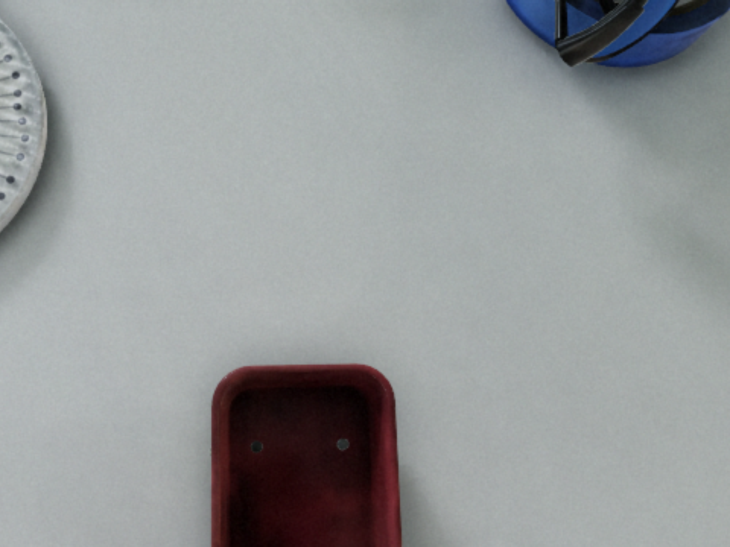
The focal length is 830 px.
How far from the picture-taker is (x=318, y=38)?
0.291 metres

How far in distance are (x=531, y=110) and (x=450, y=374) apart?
101 millimetres

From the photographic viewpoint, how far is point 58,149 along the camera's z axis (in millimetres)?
267

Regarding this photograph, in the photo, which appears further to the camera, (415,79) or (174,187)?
(415,79)

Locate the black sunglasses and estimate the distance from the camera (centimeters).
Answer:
(613, 41), 26.9 centimeters

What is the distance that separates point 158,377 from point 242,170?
7.3 centimetres

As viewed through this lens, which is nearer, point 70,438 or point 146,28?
point 70,438

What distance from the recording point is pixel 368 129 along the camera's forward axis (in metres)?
0.286

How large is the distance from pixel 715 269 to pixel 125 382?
0.206 metres

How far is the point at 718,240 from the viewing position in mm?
299

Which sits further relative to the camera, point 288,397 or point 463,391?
point 463,391

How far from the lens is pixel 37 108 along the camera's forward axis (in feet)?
0.855

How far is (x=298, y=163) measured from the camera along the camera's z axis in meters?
0.280

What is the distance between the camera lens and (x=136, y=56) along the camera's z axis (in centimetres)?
27.9

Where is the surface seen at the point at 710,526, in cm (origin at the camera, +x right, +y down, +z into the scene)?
(11.4, 8.3, 27.4)

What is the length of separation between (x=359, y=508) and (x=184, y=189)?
11.7 centimetres

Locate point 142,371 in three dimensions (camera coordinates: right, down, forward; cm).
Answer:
(-6.9, 3.0, 25.6)

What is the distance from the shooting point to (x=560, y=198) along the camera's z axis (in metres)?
0.292
